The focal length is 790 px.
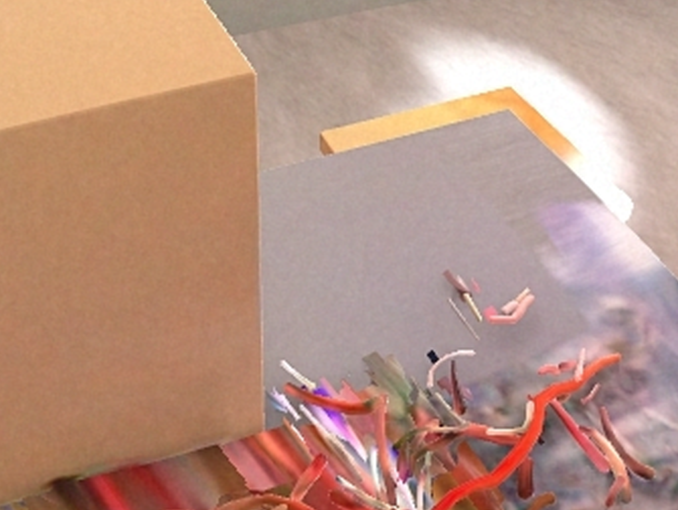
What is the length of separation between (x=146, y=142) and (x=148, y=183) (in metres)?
0.021

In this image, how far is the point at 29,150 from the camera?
11.34 inches

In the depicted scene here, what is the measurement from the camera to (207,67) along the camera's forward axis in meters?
0.312

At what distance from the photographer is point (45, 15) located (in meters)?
0.341

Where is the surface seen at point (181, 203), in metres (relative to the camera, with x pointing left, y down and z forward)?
(0.069, -0.022, 0.340)

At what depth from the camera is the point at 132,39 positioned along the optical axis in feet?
1.071

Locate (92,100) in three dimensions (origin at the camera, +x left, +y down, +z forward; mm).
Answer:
(96, -60, 292)

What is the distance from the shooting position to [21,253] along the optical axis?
321 millimetres

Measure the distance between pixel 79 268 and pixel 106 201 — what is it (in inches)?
1.53

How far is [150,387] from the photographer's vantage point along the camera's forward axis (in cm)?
42.0

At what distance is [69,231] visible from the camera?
0.324m

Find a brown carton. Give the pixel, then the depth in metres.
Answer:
(73, 304), 0.354 metres

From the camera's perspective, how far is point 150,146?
31.3 centimetres

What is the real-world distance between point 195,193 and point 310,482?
19.3cm
